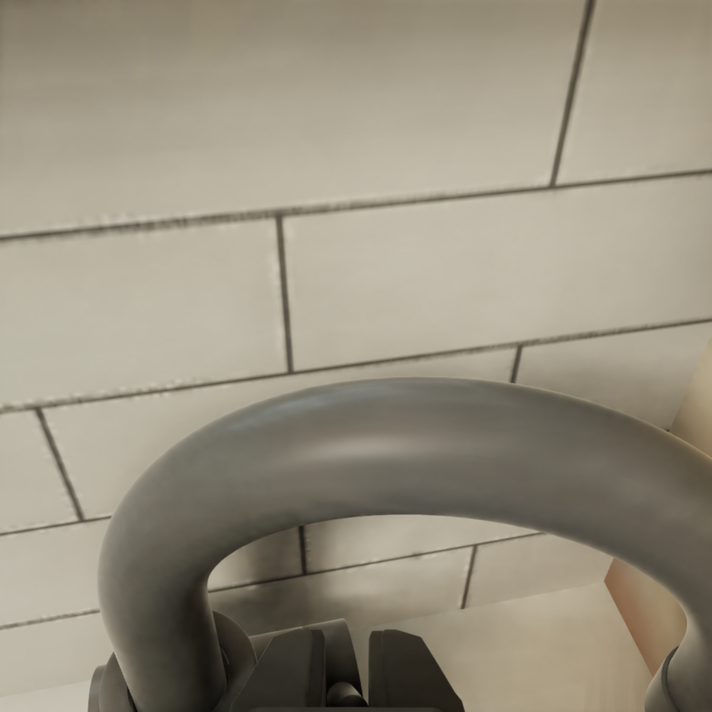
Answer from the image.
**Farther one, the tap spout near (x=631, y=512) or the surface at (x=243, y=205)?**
the surface at (x=243, y=205)

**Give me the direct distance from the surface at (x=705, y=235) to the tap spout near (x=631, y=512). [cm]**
7.6 cm

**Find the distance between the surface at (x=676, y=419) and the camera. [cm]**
18.5 cm

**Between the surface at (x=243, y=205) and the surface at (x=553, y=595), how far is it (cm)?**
17.0 cm

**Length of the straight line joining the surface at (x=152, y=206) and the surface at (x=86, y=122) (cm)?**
1.6 cm

